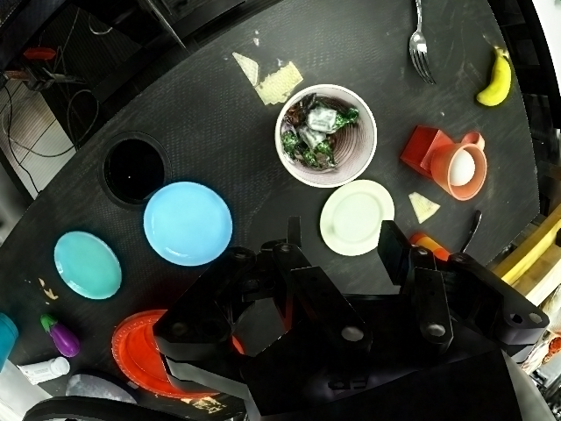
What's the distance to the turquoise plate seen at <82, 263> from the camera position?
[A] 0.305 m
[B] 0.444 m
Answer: [A]
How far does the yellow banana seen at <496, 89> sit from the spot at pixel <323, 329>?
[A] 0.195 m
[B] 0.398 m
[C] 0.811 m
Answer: [B]
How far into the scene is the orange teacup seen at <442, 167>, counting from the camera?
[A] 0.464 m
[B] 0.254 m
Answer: [B]
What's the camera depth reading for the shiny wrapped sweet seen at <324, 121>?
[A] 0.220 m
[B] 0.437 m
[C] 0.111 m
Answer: [A]
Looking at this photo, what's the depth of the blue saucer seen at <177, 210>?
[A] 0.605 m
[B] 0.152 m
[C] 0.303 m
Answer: [C]
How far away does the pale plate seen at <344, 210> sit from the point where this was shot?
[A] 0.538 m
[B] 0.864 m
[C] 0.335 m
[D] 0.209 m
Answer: [C]
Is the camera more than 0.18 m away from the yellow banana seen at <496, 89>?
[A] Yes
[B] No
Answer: [A]
